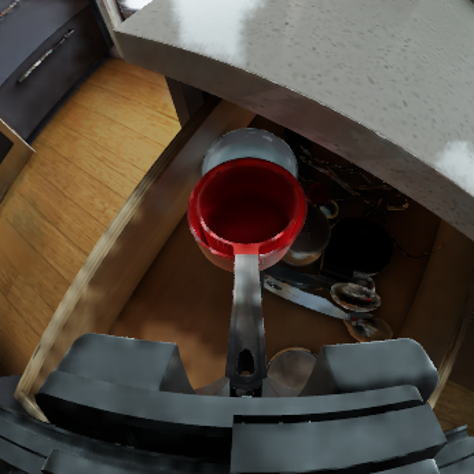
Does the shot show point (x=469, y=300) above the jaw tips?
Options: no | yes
yes
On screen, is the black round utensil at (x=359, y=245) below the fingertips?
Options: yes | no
no
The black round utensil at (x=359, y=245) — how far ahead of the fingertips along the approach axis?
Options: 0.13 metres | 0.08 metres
0.13 metres
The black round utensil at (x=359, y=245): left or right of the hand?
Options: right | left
right
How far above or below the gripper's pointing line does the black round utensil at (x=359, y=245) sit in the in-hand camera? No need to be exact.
Up 0.02 metres.
